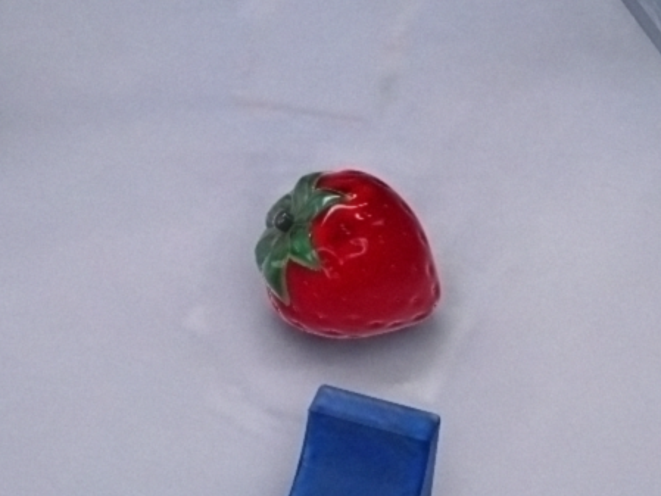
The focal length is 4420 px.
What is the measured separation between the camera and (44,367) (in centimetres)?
107.0

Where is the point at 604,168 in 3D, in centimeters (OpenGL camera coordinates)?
(7.1, 2.1, -114.7)

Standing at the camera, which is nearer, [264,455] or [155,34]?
[264,455]

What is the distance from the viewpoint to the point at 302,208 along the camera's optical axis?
1069mm

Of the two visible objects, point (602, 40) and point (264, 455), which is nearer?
point (264, 455)

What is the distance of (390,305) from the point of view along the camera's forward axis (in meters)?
1.07

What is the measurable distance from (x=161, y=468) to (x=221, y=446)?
0.66 inches

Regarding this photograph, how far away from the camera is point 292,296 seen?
1068 mm

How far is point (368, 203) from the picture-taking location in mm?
1064

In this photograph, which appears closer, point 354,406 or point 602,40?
point 354,406

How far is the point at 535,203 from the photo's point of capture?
1134 millimetres

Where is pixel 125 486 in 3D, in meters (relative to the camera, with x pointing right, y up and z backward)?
(-0.048, -0.056, -1.039)

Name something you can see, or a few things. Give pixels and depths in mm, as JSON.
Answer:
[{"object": "blue block", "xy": [342, 482], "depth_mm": 1024}, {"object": "red strawberry", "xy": [346, 258], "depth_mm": 1060}]

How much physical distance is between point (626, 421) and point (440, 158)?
0.354 feet

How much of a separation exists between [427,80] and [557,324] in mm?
102

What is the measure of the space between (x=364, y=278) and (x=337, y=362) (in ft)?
0.09

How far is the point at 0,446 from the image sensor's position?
1.05m

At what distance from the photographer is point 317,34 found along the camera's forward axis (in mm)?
1182
